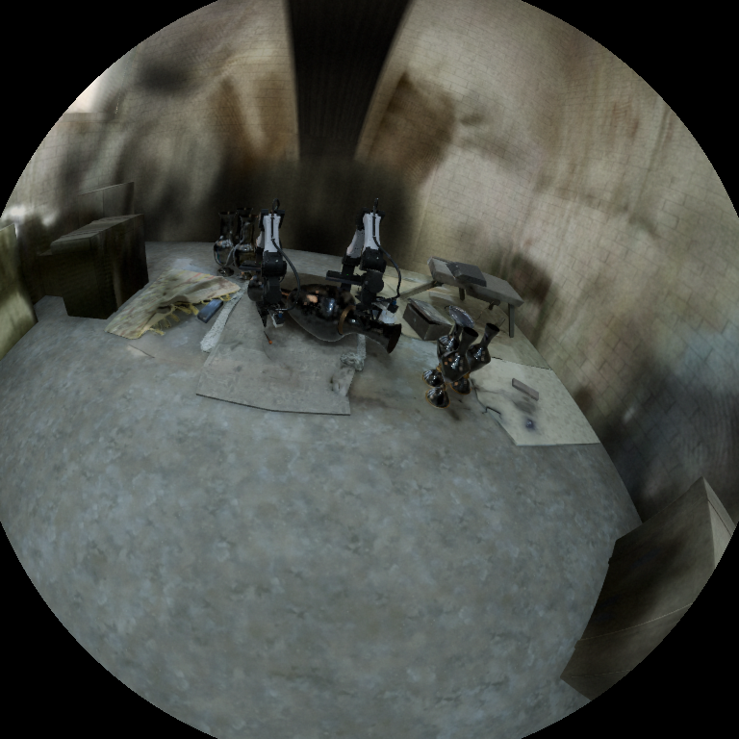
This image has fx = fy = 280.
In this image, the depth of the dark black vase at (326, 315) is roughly 1002 mm.
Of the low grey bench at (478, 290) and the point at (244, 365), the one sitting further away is the low grey bench at (478, 290).
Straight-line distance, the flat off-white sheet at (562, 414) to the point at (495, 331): 701 mm.
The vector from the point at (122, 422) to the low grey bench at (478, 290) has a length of 1750 mm.
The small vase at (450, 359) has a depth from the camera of 904 mm.
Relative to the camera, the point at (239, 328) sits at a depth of 1079 mm.
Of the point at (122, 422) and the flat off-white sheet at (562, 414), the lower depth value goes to the point at (122, 422).
